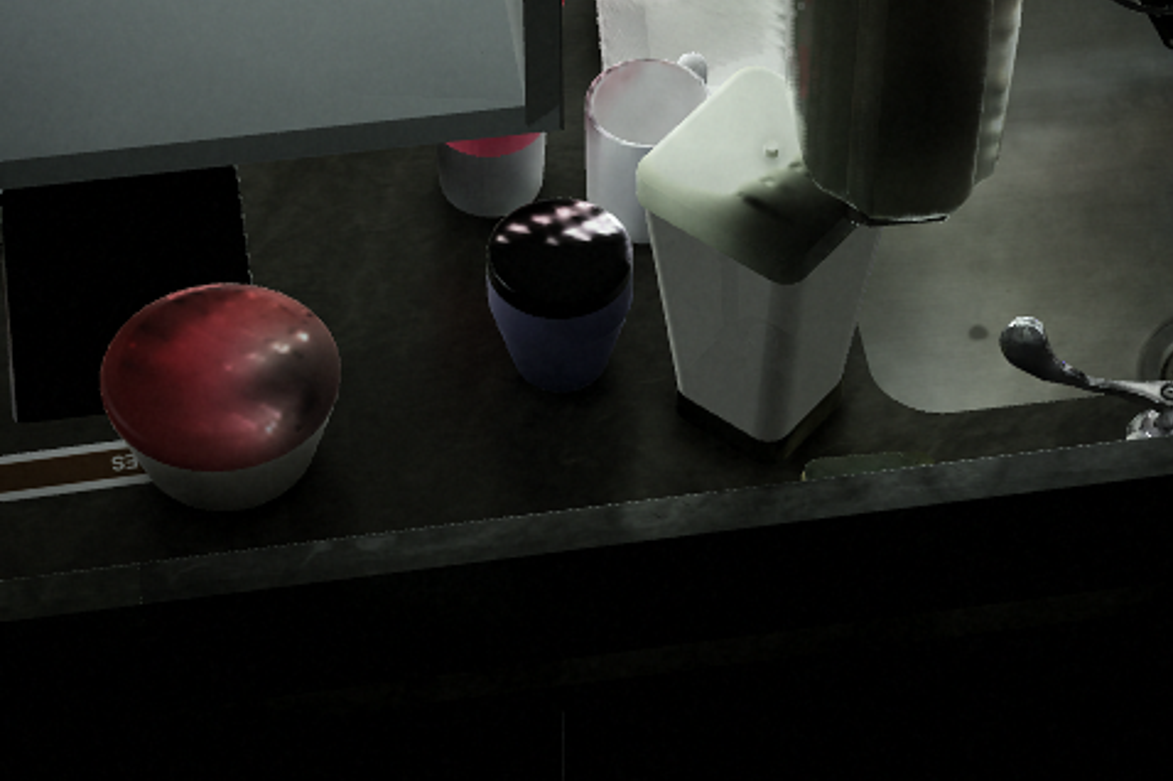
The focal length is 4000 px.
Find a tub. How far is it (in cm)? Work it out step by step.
Pixel: (209, 443)
Opposite edges: (108, 346), (321, 435)
Apparent size = sqrt((321 - 108)**2 + (435 - 346)**2) = 231 px
Actual size ~ 13.6 cm
Distance = focal length * actual size / apparent size = 4000 * 13.6 / 231 = 235.5 cm
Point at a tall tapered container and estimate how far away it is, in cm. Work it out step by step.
Pixel: (759, 313)
Opposite edges: (657, 284), (878, 244)
Apparent size = sqrt((878 - 657)**2 + (284 - 244)**2) = 225 px
Actual size ~ 12.8 cm
Distance = focal length * actual size / apparent size = 4000 * 12.8 / 225 = 227.6 cm
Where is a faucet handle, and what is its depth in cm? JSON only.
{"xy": [1166, 396], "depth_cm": 232.2}
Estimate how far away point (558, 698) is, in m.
2.262
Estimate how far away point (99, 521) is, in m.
2.318
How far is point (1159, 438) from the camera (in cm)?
225.5
